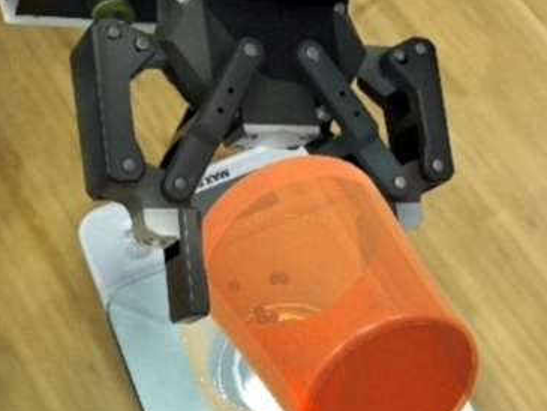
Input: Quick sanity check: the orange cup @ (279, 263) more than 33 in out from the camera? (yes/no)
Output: no
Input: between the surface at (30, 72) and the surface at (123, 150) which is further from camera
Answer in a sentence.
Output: The surface at (30, 72) is the farther one.
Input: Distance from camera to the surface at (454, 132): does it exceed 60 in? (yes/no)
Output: no
